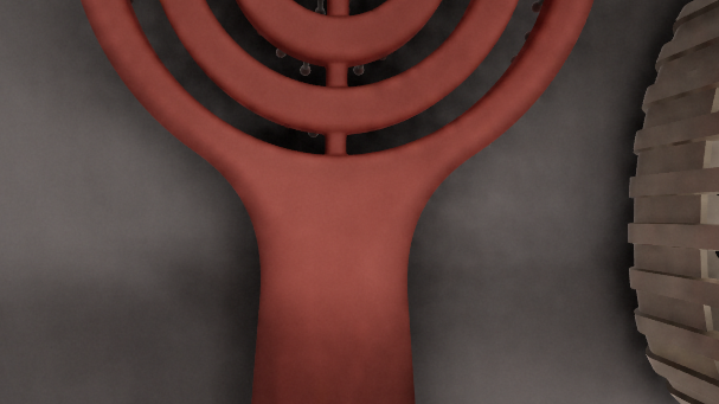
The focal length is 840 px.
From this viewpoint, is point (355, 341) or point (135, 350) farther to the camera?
point (135, 350)

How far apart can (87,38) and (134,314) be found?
49mm

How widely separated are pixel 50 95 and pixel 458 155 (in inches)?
2.85

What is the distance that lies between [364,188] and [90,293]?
5.5 centimetres

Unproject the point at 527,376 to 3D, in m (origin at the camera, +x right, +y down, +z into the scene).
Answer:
(0.031, 0.032, 0.154)

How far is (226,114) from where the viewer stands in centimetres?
14.8

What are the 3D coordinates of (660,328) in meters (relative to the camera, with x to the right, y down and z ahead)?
(0.049, 0.021, 0.137)

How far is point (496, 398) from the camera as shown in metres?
0.15

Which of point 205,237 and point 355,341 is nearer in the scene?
point 355,341

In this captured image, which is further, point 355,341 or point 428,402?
point 428,402

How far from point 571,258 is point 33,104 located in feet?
0.33

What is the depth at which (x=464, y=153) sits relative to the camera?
0.12m

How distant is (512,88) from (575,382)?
0.213 feet

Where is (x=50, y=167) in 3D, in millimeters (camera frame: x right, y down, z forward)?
(-53, -6, 144)

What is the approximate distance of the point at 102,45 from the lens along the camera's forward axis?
0.368 ft

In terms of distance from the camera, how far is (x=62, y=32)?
0.473ft

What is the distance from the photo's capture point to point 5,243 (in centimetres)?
14.3

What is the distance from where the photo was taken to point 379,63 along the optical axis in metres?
0.15

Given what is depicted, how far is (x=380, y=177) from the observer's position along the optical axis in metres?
0.12

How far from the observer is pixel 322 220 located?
12.2 cm

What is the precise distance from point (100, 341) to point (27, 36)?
0.178 feet
